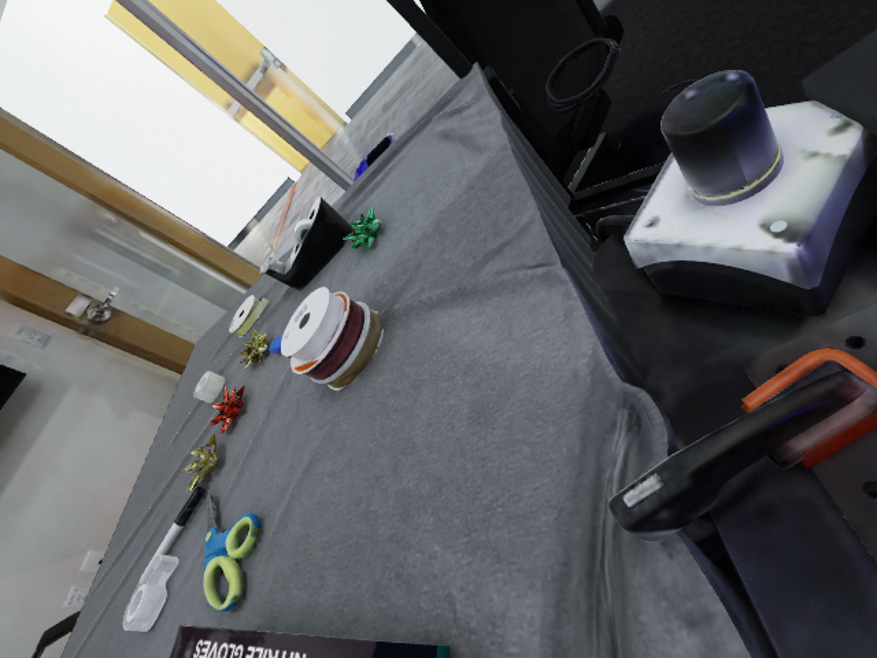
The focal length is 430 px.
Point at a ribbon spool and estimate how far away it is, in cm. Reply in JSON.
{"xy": [252, 311], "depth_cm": 81.1}
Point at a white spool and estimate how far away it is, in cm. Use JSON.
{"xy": [321, 311], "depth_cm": 43.4}
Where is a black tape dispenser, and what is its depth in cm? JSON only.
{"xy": [319, 250], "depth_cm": 67.4}
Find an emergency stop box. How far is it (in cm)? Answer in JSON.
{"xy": [702, 236], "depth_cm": 19.7}
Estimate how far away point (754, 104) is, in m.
0.166
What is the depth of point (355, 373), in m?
0.449
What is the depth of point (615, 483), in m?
0.218
